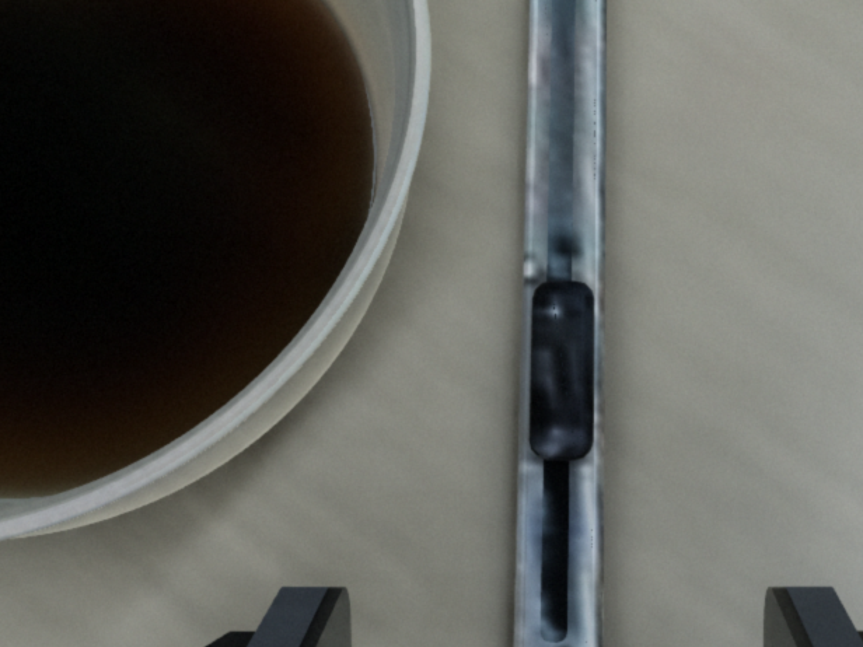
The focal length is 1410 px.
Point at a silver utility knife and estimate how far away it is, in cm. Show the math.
Location: (566, 373)
Opposite edges: (522, 284), (605, 284)
Size in the image = 605 - 522 = 83 px
Real size: about 1.3 cm
Depth = focal length * real size / size in the image = 1410 * 1.3 / 83 = 22.1 cm
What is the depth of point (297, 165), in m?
0.21
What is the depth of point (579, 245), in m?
0.22
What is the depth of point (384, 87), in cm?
20.7
